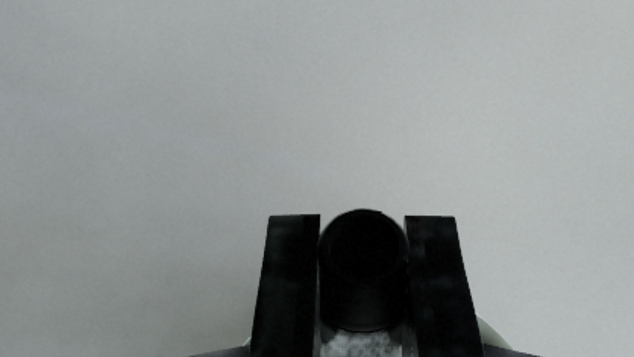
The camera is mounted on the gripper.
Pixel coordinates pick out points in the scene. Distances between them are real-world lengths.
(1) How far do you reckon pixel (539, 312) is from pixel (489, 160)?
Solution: 6 centimeters.
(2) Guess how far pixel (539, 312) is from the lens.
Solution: 30 centimeters.
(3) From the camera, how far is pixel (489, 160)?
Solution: 31 centimeters.
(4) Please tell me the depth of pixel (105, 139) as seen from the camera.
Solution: 32 centimeters.
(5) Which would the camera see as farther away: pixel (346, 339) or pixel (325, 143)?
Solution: Pixel (325, 143).
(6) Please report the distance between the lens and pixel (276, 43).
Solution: 32 centimeters.
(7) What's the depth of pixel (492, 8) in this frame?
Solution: 32 centimeters.
